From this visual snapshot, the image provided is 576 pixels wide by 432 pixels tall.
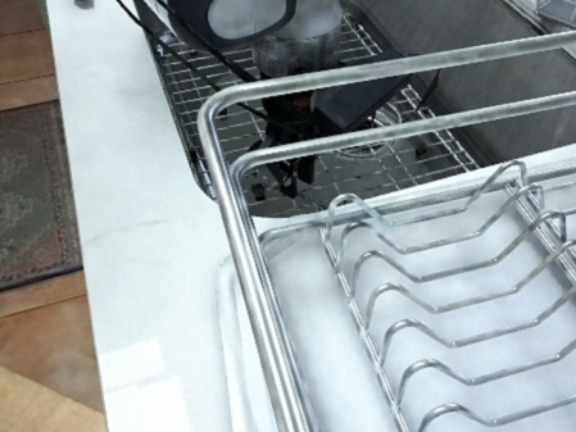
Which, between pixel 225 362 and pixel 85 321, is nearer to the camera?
pixel 225 362

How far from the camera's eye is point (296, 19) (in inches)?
21.38

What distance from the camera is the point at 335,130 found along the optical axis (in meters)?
0.556

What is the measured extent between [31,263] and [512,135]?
4.263 feet

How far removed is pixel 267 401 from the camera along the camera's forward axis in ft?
1.109

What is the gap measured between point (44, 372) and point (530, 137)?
116.5cm

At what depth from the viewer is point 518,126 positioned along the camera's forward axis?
2.367 feet

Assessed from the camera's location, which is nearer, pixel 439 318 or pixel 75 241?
pixel 439 318

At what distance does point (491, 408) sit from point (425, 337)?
5.6 cm

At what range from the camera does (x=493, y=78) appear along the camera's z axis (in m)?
0.752

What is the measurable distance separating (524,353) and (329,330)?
0.384 ft

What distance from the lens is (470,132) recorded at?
826mm

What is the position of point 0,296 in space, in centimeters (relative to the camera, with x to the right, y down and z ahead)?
(-70.6, 19.9, 154.5)

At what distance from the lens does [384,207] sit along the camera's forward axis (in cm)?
40.4

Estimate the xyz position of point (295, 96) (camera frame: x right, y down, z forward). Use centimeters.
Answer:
(0.8, -11.9, 60.6)

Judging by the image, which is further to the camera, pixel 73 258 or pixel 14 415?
pixel 73 258

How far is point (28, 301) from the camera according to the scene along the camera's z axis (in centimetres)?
153.0
